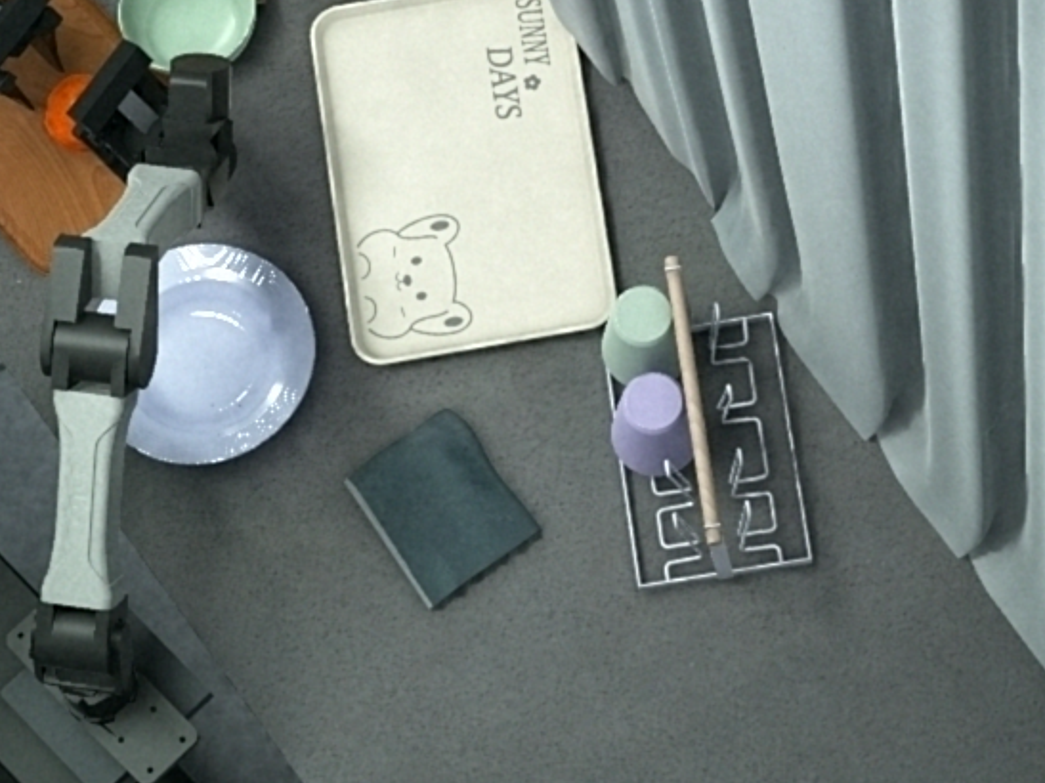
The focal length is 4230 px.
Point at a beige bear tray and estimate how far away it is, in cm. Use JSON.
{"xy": [423, 258], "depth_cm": 411.4}
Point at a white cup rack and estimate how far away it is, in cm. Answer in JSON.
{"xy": [690, 392], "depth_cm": 387.3}
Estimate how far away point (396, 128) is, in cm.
416.0
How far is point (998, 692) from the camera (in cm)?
392.5
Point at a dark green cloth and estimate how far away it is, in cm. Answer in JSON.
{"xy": [459, 508], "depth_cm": 402.6}
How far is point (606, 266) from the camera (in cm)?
408.1
